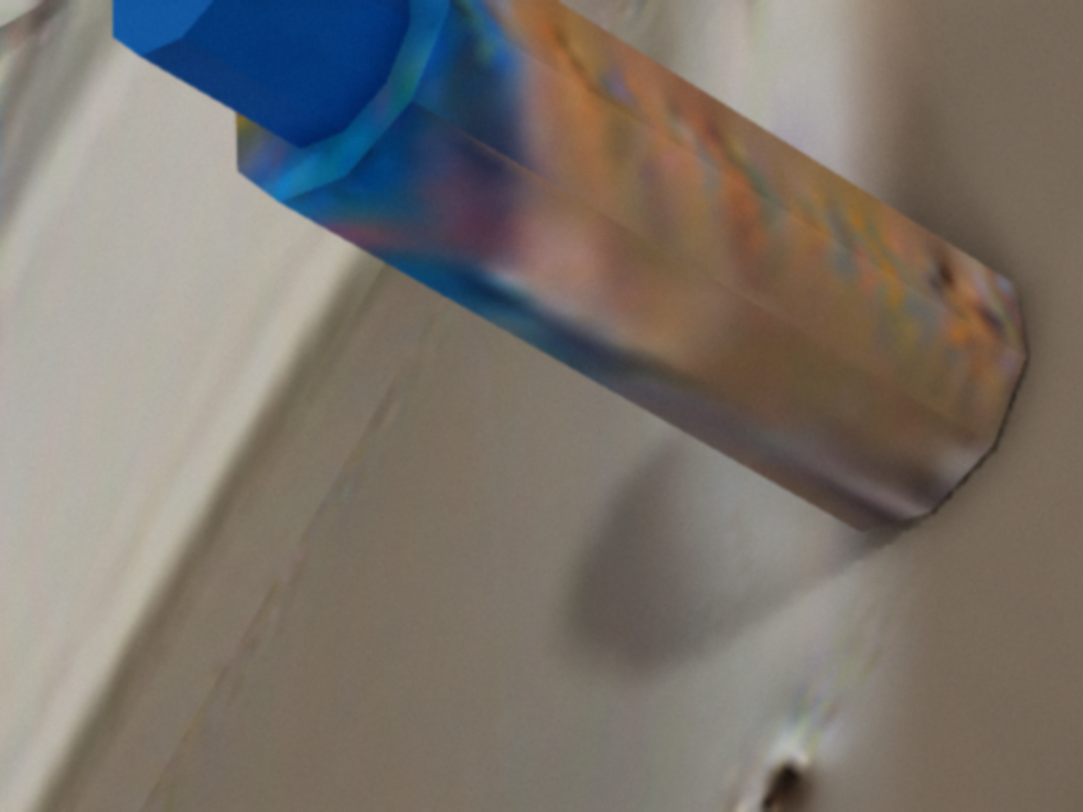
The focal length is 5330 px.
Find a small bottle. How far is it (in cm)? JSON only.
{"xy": [754, 350], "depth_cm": 56.3}
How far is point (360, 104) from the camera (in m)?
0.537
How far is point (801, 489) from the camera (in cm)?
58.4
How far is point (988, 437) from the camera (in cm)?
58.0
